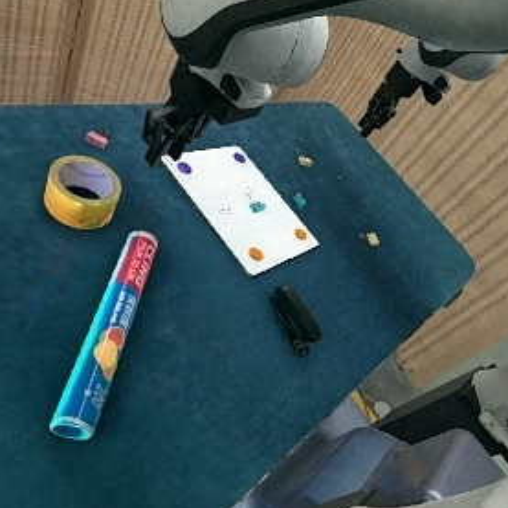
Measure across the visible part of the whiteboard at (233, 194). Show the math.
Real size ≈ 29.9 cm
Edges: (200, 150), (285, 263)
Apparent size = √((285 - 200)² + (263 - 150)²) = 141 px
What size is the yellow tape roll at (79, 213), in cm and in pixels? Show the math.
Real size ≈ 11.2 cm
Edges: (73, 227), (90, 157)
Apparent size = √((90 - 73)² + (227 - 157)²) = 72 px
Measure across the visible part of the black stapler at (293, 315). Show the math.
Real size ≈ 11.0 cm
Edges: (279, 286), (308, 344)
Apparent size = √((308 - 279)² + (344 - 286)²) = 65 px
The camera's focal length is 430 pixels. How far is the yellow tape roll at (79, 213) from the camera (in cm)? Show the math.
Depth = focal length · real size / apparent size = 430 · 11.2 / 72 = 66.9 cm
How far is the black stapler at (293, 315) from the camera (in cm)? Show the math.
Depth = focal length · real size / apparent size = 430 · 11.0 / 65 = 72.8 cm
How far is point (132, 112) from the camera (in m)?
0.857
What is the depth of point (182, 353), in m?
0.605
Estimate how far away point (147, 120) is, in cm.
57.0
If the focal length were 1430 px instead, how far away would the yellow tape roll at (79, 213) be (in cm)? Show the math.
Depth = focal length · real size / apparent size = 1430 · 11.2 / 72 = 222.4 cm
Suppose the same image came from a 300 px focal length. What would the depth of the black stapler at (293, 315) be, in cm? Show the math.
Depth = focal length · real size / apparent size = 300 · 11.0 / 65 = 50.8 cm
